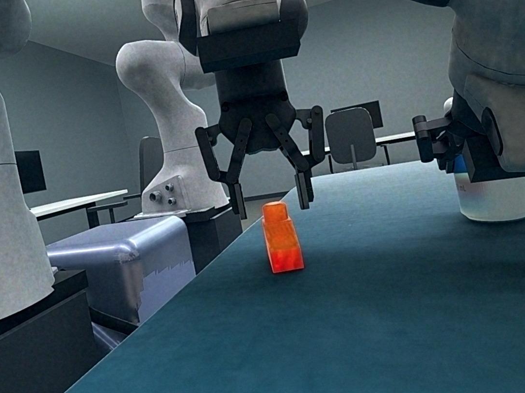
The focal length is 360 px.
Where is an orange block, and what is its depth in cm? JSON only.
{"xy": [275, 228], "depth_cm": 36.5}
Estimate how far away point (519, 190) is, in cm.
35.4
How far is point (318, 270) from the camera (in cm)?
33.0
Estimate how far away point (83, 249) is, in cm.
52.0
